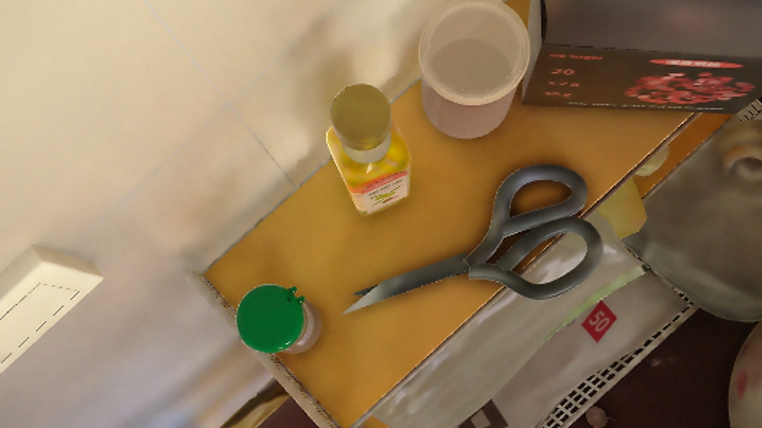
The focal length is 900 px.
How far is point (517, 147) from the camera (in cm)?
65.0
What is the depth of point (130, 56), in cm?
37.6
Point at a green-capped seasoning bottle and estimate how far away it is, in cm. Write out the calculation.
Location: (274, 326)
Edge pixels: (235, 316), (304, 320)
Span in the image = sqrt((304 - 235)^2 + (320 - 316)^2) = 69 px
True span ≈ 4.2 cm
Distance = focal length * true span / span in the image = 900 * 4.2 / 69 = 54.8 cm
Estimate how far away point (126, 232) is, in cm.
53.1
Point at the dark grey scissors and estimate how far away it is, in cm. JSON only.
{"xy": [543, 218], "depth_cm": 62.8}
